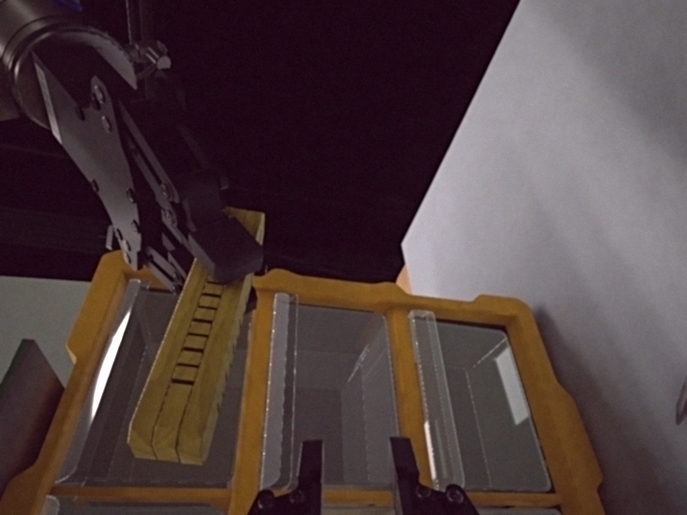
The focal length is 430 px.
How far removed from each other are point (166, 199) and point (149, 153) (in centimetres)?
1.5

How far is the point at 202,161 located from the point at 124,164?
3.0cm

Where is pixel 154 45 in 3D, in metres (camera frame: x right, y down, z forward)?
(-0.111, -0.125, 0.253)

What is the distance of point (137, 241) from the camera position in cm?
17.7

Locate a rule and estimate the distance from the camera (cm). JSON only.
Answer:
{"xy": [204, 340], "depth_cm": 12.5}

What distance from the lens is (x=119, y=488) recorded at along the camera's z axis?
0.203 m

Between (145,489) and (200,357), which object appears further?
(145,489)

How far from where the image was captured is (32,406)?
0.203m

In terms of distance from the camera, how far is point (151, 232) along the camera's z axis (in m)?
0.175

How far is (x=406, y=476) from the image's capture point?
0.482ft

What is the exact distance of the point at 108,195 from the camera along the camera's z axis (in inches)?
7.26

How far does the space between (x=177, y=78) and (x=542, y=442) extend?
11.39 inches

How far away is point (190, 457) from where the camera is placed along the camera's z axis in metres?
0.112

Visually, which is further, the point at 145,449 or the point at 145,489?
the point at 145,489

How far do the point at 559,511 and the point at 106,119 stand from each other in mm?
310

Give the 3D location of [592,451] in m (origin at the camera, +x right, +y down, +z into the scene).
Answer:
(0.154, 0.120, 0.266)

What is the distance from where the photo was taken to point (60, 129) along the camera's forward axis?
0.202 metres
